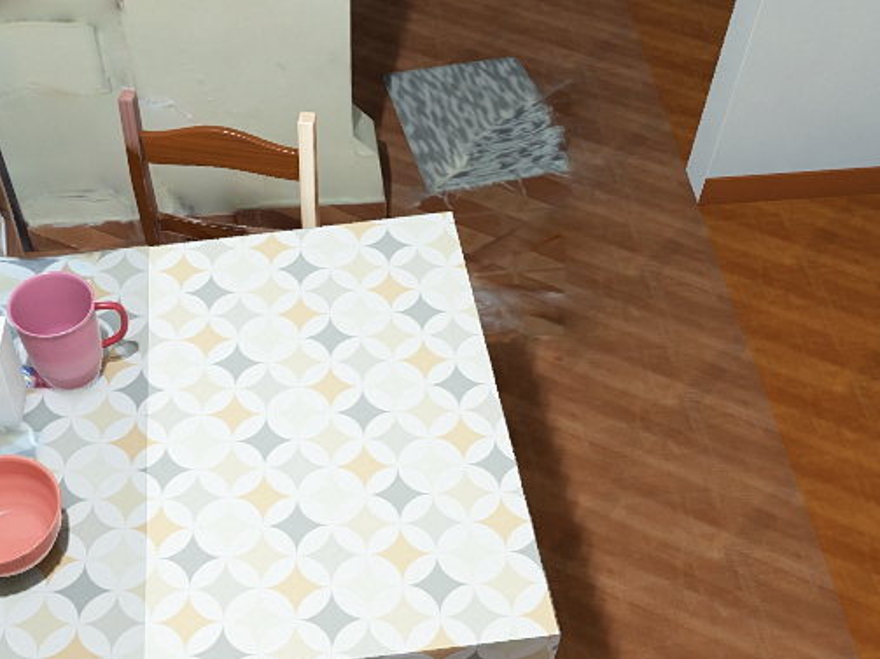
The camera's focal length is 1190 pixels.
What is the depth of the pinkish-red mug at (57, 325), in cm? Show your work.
True span ≈ 15.7 cm
Endpoints: (12, 293), (102, 356)
Span in pixels = √((102 − 12)² + (356 − 293)²) = 110 px
Distance = focal length × true span / span in pixels = 1190 × 15.7 / 110 = 169.8 cm
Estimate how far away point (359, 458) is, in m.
1.73
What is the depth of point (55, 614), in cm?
158.7
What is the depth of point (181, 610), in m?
1.59
